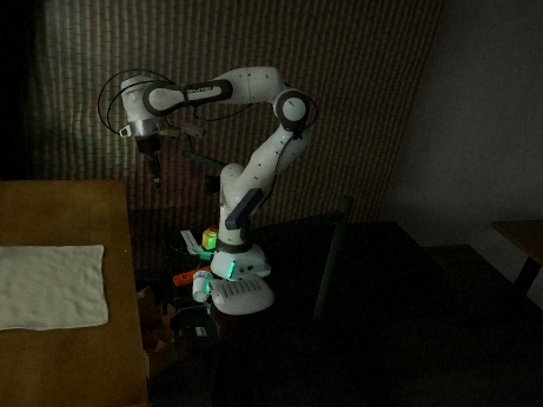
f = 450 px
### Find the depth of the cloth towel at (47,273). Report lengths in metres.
1.46 metres.

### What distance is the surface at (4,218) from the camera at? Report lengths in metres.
1.68 metres.

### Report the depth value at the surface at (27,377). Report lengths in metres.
1.13 metres.

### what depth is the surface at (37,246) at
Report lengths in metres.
1.56 metres.

